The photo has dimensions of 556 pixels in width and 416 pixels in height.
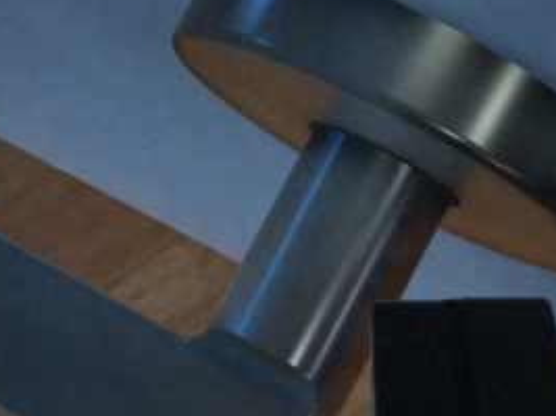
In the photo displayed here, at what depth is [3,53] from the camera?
39.1cm

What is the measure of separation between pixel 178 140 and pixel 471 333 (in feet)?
1.01

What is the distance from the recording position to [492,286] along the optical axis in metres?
0.32

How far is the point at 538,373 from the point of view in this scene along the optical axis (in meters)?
0.06

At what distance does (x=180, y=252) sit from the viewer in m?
1.16

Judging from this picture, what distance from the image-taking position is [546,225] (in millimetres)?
140

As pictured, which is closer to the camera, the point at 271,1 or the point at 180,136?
the point at 271,1

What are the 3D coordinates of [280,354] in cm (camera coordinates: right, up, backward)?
(0.0, -1.8, -14.5)

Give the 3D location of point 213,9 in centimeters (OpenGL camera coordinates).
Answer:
(-0.8, 2.4, -14.1)

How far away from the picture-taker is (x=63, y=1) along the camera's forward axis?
0.24 meters

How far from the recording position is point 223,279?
114.2cm

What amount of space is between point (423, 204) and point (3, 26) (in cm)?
20.4

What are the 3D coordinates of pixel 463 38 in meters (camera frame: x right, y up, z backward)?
(0.020, 0.018, -0.126)

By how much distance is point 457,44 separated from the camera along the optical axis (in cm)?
12.6

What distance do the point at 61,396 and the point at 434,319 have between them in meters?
0.10

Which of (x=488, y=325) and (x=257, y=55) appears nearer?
(x=488, y=325)

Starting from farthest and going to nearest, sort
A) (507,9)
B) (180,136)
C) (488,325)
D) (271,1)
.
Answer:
(180,136) → (271,1) → (507,9) → (488,325)

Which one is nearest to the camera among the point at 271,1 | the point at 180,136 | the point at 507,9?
the point at 507,9

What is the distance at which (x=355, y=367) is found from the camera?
15.0cm

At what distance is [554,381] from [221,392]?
92mm

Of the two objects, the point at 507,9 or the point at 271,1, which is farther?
the point at 271,1

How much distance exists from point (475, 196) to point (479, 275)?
0.548ft
